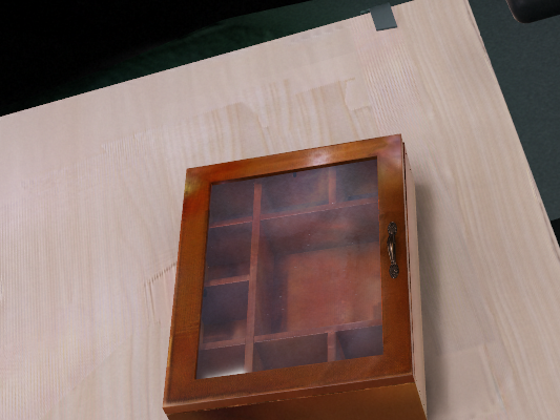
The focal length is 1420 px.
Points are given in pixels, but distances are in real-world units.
(1) The spot at pixel (280, 406) from the spot at pixel (306, 151), distance? Tell me briefly.
Solution: 256 mm or so.
(2) The spot at pixel (193, 343) from the spot at pixel (191, 192), distance? Tell me briefly.
Solution: 169 mm or so.
(3) The spot at pixel (313, 372) from the spot at pixel (350, 402), distance? Tell me briefly.
Solution: 36 mm or so.
(4) What's the range from the camera to the spot at pixel (191, 192)? Tell me briefly.
Solution: About 1227 mm.
